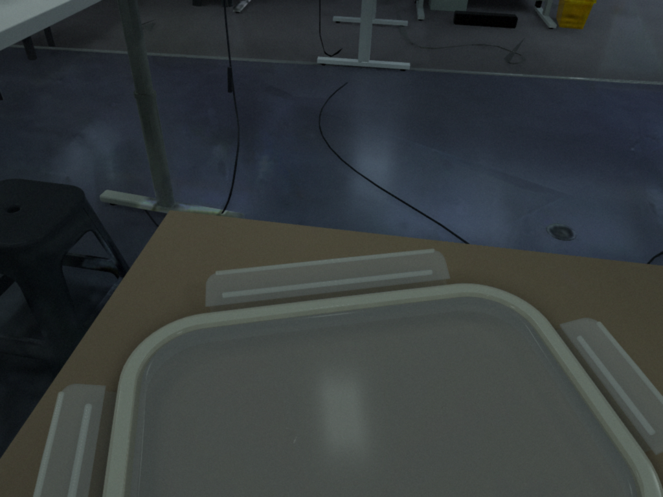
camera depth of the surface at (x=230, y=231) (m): 0.308
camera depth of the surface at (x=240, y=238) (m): 0.303
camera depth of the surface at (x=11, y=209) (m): 1.217
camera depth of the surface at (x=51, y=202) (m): 1.230
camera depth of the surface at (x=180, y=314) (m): 0.254
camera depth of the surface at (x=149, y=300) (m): 0.260
